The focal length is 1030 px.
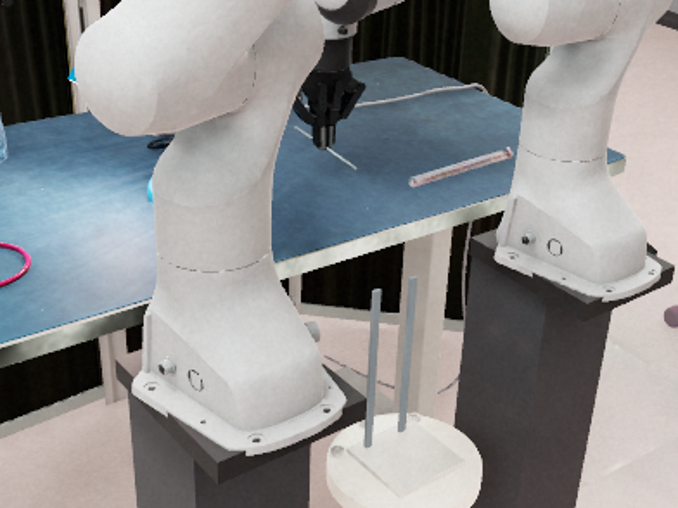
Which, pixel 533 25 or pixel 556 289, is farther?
pixel 556 289

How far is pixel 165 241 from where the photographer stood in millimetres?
976

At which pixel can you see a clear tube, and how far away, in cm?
[473,163], 159.1 cm

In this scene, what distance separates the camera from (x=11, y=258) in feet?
4.287

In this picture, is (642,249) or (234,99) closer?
(234,99)

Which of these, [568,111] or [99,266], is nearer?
[568,111]

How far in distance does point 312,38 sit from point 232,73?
0.121 m

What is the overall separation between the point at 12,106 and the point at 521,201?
1004 millimetres

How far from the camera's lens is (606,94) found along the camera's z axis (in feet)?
3.963

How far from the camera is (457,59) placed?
2.199m

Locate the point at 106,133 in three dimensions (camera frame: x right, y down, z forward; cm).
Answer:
(-36.7, -19.0, 167.3)

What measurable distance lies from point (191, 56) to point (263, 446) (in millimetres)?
361

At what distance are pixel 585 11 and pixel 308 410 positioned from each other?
53.2 centimetres

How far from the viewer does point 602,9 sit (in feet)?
3.751

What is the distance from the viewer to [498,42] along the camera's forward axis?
7.108 feet

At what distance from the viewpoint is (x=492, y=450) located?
1454 millimetres

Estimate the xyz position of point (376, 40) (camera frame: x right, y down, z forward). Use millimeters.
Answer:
(80, -456, 2213)

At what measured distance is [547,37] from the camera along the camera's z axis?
44.72 inches
